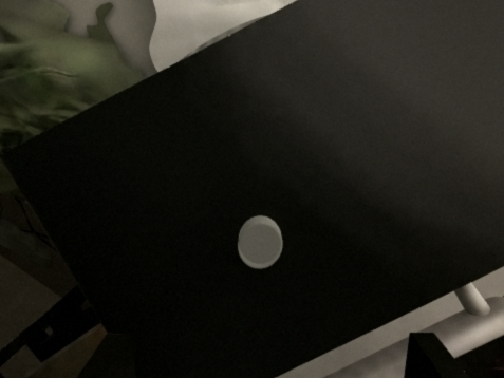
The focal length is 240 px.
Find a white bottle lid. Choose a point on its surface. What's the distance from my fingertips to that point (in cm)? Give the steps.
Where the fingertips would meet: at (270, 325), depth: about 8.6 cm
White bottle lid: at (267, 234), depth: about 13.4 cm
Ahead = object depth - fingertip depth = 13.4 - 8.6 = 4.8 cm
Right of the fingertips: about 0.1 cm
Down from the fingertips: about -1.7 cm
Straight-line distance = sqrt(ahead^2 + right^2 + down^2) = sqrt(4.8^2 + 0.1^2 + (-1.7)^2) = 5.1 cm
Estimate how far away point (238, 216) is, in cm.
14.1
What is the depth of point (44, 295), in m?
1.127
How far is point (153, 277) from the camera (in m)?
0.143
